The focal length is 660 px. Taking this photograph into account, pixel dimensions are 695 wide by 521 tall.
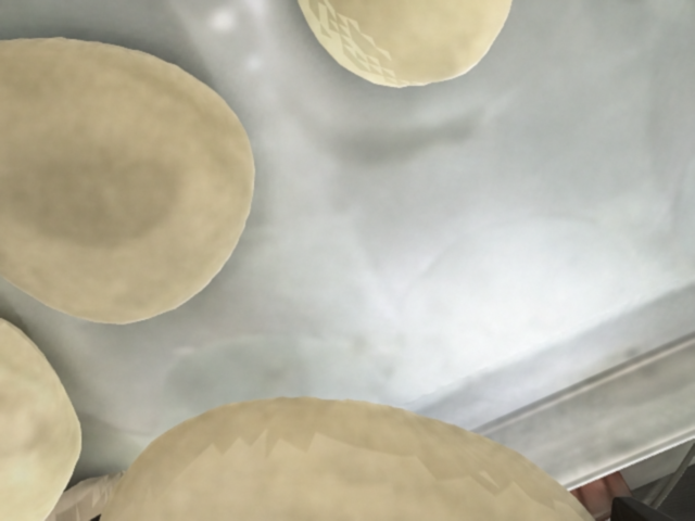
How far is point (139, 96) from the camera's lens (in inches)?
4.95

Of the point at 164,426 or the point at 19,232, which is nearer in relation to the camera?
the point at 19,232

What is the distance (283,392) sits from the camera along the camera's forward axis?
0.726ft

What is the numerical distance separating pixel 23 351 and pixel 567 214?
158mm

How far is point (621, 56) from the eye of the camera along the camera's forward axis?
172 millimetres

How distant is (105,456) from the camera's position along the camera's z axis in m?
0.224

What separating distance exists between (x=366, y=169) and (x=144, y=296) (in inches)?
2.77

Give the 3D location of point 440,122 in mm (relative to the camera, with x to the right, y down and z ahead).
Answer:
(25, -37, 174)

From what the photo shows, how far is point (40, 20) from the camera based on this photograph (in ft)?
0.472

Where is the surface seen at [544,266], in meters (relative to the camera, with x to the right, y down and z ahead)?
(0.063, 0.002, 0.209)

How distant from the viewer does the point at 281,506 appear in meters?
0.080

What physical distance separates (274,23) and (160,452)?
0.102 meters

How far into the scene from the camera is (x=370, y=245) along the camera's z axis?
193mm

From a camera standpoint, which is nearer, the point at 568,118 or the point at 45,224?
the point at 45,224

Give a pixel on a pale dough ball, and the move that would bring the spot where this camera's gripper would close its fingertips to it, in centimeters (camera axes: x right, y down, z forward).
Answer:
(135,243), offset (-4.7, -4.9, 1.9)

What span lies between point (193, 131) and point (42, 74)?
0.029 metres

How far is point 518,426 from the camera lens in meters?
0.247

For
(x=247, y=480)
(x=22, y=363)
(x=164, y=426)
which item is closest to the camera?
(x=247, y=480)
